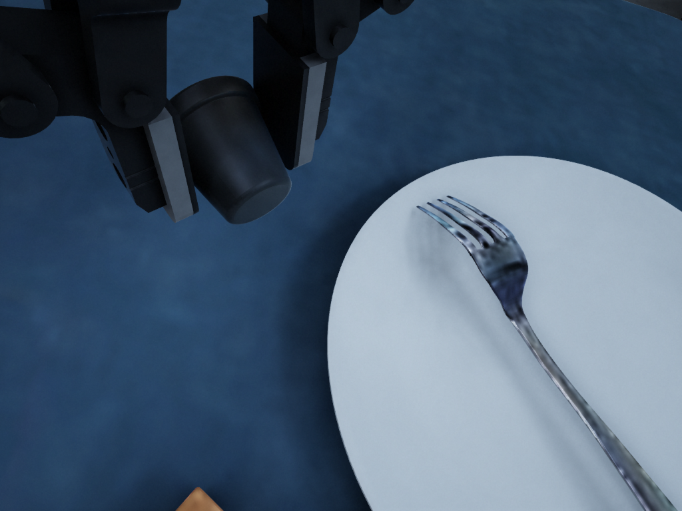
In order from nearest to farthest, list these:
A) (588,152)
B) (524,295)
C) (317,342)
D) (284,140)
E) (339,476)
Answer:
1. (284,140)
2. (339,476)
3. (317,342)
4. (524,295)
5. (588,152)

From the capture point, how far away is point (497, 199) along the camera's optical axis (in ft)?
0.73

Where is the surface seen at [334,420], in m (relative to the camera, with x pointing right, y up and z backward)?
(-0.003, -0.060, -0.171)

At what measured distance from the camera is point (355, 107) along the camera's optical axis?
0.26 m

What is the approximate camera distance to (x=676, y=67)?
0.33 metres

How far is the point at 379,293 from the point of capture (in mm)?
186

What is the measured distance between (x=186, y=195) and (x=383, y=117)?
162mm

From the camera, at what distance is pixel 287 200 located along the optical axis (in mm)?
216

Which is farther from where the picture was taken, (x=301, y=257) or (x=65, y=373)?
(x=301, y=257)

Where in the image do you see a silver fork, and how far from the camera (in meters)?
[505, 257], 0.182 meters

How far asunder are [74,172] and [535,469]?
0.22 meters

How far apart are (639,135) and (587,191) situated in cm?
8.9

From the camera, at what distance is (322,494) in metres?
0.16

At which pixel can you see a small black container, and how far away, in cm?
(233, 149), 11.9 cm

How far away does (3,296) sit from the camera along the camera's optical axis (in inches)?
6.81

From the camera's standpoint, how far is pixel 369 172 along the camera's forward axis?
233 millimetres

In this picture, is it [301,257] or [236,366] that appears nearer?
[236,366]

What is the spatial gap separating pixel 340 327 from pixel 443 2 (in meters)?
0.26

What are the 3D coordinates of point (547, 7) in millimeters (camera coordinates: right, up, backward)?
(149, 179, -341)
